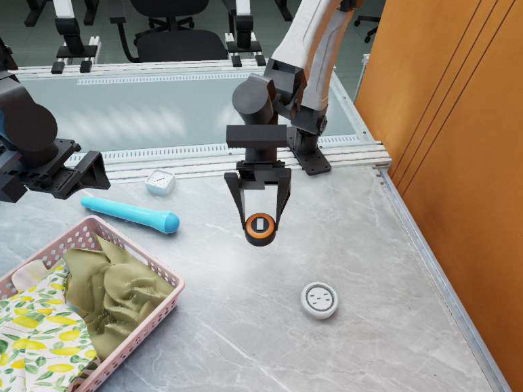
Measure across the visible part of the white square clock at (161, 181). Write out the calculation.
Physical size ~ 6.5 cm
Opposite edges: (147, 178), (174, 185)
Size in pixels = sqrt((174 - 147)**2 + (185 - 178)**2) = 28 px
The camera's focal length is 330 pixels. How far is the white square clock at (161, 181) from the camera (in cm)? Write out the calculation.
Depth = focal length * physical size / size in pixels = 330 * 6.5 / 28 = 76.6 cm
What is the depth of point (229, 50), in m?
1.23
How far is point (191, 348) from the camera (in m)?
0.58
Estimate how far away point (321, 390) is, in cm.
55.1
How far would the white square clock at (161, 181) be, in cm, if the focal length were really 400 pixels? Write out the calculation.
Depth = focal length * physical size / size in pixels = 400 * 6.5 / 28 = 92.9 cm
